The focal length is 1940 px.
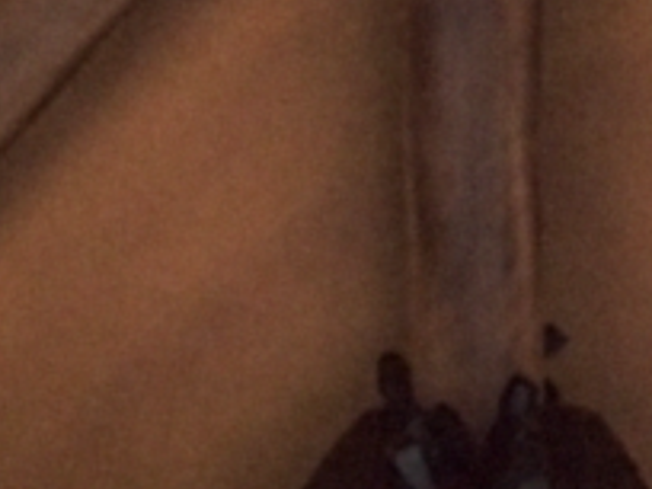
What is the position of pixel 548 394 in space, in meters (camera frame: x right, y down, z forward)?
(0.010, 0.007, 0.091)

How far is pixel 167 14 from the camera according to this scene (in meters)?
0.087

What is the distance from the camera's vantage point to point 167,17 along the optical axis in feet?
0.286

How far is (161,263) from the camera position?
0.093 meters

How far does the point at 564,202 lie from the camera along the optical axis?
3.51 inches

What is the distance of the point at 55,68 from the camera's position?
82 mm

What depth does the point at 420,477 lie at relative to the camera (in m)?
0.076

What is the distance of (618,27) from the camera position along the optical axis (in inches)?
3.35

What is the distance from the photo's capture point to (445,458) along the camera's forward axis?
3.15 inches

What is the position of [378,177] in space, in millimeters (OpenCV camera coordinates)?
(2, -3, 90)

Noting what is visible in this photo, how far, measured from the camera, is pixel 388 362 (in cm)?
8.7

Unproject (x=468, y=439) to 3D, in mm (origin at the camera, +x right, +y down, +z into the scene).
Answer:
(6, 8, 82)
